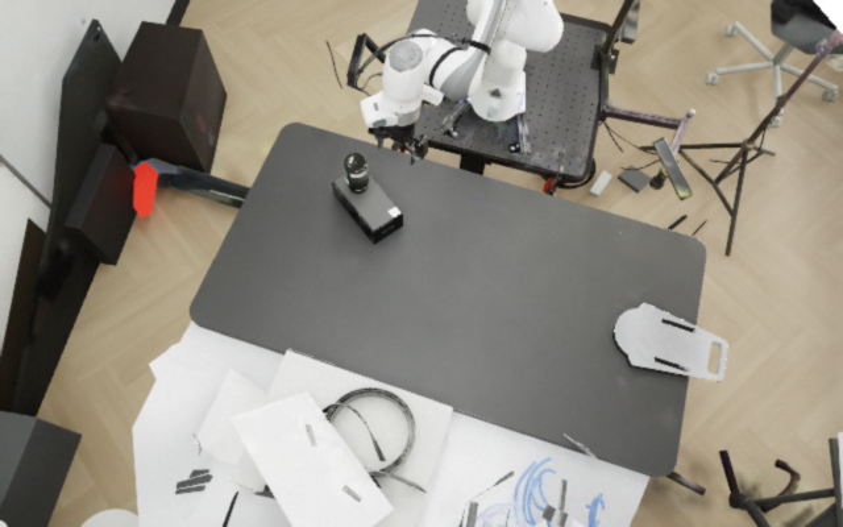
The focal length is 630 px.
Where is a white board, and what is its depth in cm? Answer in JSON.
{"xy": [331, 490], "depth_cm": 126.2}
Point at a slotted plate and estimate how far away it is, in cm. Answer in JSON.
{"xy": [642, 352], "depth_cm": 162.7}
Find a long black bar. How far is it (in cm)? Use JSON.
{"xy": [210, 189], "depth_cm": 255.6}
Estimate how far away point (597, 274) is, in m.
1.739
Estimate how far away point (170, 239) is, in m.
2.558
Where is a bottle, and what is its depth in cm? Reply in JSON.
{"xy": [356, 178], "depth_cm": 165.2}
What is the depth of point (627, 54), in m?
3.047
